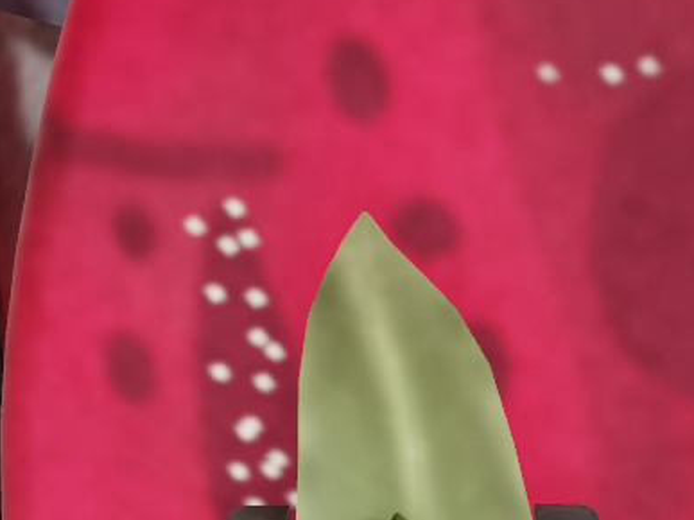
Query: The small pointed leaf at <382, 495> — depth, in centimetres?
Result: It's roughly 13.6 centimetres from the lens.
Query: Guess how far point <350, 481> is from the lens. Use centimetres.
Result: It's 13.7 centimetres away.
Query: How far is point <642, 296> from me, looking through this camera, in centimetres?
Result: Point <642, 296> sits about 17.5 centimetres away.
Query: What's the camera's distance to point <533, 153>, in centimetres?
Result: Close to 17.2 centimetres.
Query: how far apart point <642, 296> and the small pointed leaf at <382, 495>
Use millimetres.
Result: My estimate is 62 millimetres.
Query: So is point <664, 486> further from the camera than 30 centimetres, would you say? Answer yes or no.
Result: No.
